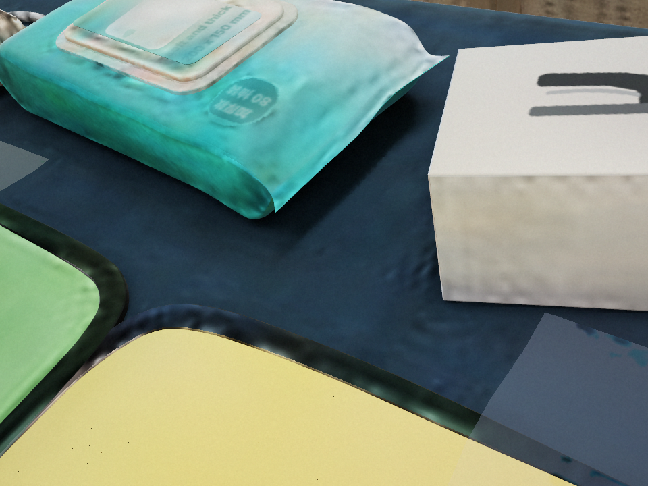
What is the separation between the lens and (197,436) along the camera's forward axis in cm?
23.1

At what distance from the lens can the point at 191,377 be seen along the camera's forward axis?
0.247 metres

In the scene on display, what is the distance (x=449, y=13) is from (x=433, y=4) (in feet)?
0.043

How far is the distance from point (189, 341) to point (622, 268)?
130 millimetres

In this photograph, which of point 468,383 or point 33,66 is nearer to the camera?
point 468,383

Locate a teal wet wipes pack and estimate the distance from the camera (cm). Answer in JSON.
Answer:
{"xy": [219, 119], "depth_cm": 27.8}

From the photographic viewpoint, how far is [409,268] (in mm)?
263

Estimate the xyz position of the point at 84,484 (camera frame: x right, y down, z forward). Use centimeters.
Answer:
(-6.7, 6.8, 22.7)

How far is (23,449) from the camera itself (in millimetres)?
241

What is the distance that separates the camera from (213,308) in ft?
0.870

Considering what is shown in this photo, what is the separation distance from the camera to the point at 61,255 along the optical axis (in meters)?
0.303

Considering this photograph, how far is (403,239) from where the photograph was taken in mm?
274

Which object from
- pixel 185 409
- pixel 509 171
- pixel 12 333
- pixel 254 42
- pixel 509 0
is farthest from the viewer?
pixel 509 0

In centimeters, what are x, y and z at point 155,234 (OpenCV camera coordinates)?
(-6.4, -0.3, 30.6)

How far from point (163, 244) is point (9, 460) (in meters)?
0.095

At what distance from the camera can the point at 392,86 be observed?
0.969ft

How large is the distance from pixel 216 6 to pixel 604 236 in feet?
0.614

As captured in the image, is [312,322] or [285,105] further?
[285,105]
